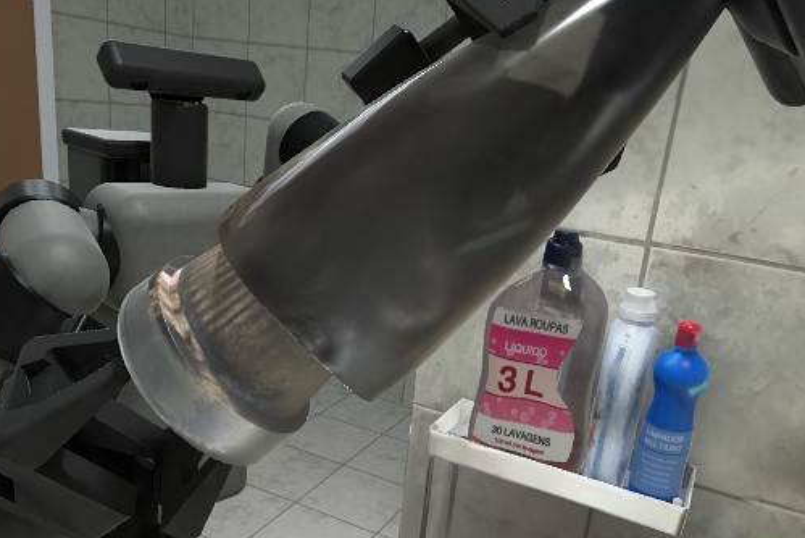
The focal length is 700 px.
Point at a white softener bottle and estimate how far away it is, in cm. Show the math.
Position in the image: (605, 427)
Edge pixels: (600, 481), (636, 321)
Size in the image = sqrt((636 - 600)^2 + (481 - 321)^2) = 164 px
Physical size: about 20.6 cm
Distance from the camera = focal length * physical size / size in the image = 700 * 20.6 / 164 = 87.9 cm
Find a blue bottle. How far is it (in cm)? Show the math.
Position in the image: (662, 441)
Edge pixels: (648, 497), (688, 350)
Size in the image = sqrt((688 - 648)^2 + (497 - 350)^2) = 152 px
Physical size: about 18.8 cm
Distance from the camera = focal length * physical size / size in the image = 700 * 18.8 / 152 = 86.6 cm
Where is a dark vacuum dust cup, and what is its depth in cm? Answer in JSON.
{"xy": [387, 256], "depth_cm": 24.5}
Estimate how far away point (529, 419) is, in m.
0.889
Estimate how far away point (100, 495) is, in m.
0.312
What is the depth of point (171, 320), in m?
0.279
